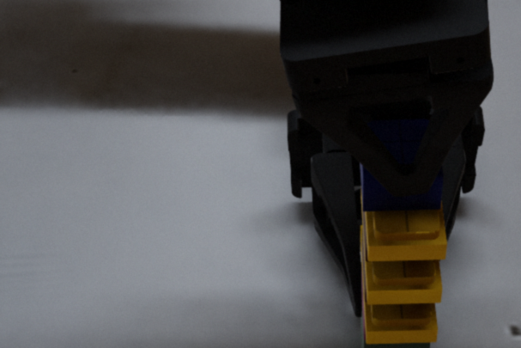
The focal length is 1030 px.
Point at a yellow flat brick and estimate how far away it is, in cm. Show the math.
Location: (420, 229)
Edges: (366, 234), (445, 230)
Span in the image = sqrt((445 - 366)^2 + (234 - 230)^2) = 79 px
Real span ≈ 3.2 cm
Distance from the camera = focal length * real span / span in the image = 1030 * 3.2 / 79 = 41.7 cm
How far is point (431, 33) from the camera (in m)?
0.32
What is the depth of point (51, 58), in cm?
69.6
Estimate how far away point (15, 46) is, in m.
0.70
